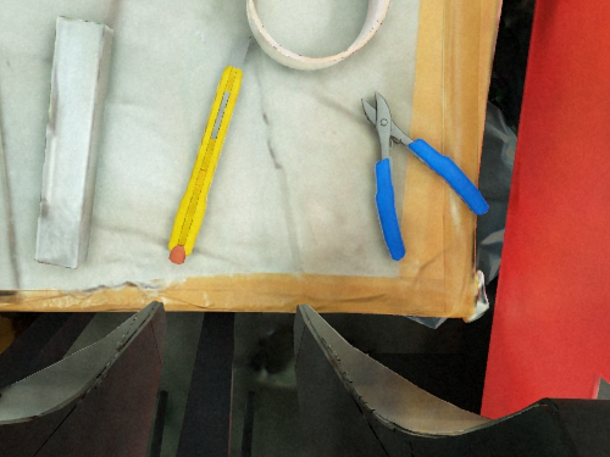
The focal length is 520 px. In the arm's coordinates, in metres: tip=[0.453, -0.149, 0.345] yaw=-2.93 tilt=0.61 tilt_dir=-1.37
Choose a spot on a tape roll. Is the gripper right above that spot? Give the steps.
Tape roll: pixel (375, 18)
Spot straight below the gripper: (239, 184)
Offset right in the image ~ 0.083 m
Offset up in the image ~ 0.110 m
Image right, in the arm's axes = (cos(yaw), sin(yaw)) = (cos(-2.93), sin(-2.93)) = (-0.978, -0.210)
Image up, in the arm's axes = (-sin(yaw), cos(yaw)) = (0.210, -0.978)
Move = offset right * image right + offset up * image up = 0.083 * (-0.978, -0.210) + 0.110 * (0.210, -0.978) = (-0.058, -0.125) m
New position = tip + move = (0.453, -0.149) + (-0.058, -0.125) = (0.395, -0.274) m
Distance to move = sqrt((-0.058)**2 + (-0.125)**2) = 0.138 m
Lined up (within 0.02 m)? 0.138 >= 0.02, so no
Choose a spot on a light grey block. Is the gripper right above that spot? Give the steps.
Light grey block: pixel (82, 70)
Spot straight below the gripper: (239, 184)
Offset right in the image ~ -0.105 m
Offset up in the image ~ 0.077 m
Image right, in the arm's axes = (cos(yaw), sin(yaw)) = (cos(-2.93), sin(-2.93)) = (-0.978, -0.210)
Image up, in the arm's axes = (-sin(yaw), cos(yaw)) = (0.210, -0.978)
Move = offset right * image right + offset up * image up = -0.105 * (-0.978, -0.210) + 0.077 * (0.210, -0.978) = (0.119, -0.053) m
New position = tip + move = (0.453, -0.149) + (0.119, -0.053) = (0.572, -0.202) m
Distance to move = sqrt(0.119**2 + (-0.053)**2) = 0.130 m
Lined up (within 0.02 m)? 0.130 >= 0.02, so no
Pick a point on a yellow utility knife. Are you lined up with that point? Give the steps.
Yellow utility knife: pixel (184, 237)
Spot straight below the gripper: (239, 184)
Offset right in the image ~ -0.040 m
Offset up in the image ~ -0.039 m
Image right, in the arm's axes = (cos(yaw), sin(yaw)) = (cos(-2.93), sin(-2.93)) = (-0.978, -0.210)
Image up, in the arm's axes = (-sin(yaw), cos(yaw)) = (0.210, -0.978)
Move = offset right * image right + offset up * image up = -0.040 * (-0.978, -0.210) + (-0.039) * (0.210, -0.978) = (0.031, 0.047) m
New position = tip + move = (0.453, -0.149) + (0.031, 0.047) = (0.484, -0.102) m
Distance to move = sqrt(0.031**2 + 0.047**2) = 0.056 m
Lined up (within 0.02 m)? 0.056 >= 0.02, so no
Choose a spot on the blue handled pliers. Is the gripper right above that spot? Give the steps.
Blue handled pliers: pixel (388, 201)
Spot straight below the gripper: (239, 184)
Offset right in the image ~ 0.109 m
Offset up in the image ~ -0.008 m
Image right, in the arm's axes = (cos(yaw), sin(yaw)) = (cos(-2.93), sin(-2.93)) = (-0.978, -0.210)
Image up, in the arm's axes = (-sin(yaw), cos(yaw)) = (0.210, -0.978)
Move = offset right * image right + offset up * image up = 0.109 * (-0.978, -0.210) + (-0.008) * (0.210, -0.978) = (-0.108, -0.015) m
New position = tip + move = (0.453, -0.149) + (-0.108, -0.015) = (0.345, -0.164) m
Distance to move = sqrt((-0.108)**2 + (-0.015)**2) = 0.109 m
Lined up (within 0.02 m)? 0.109 >= 0.02, so no
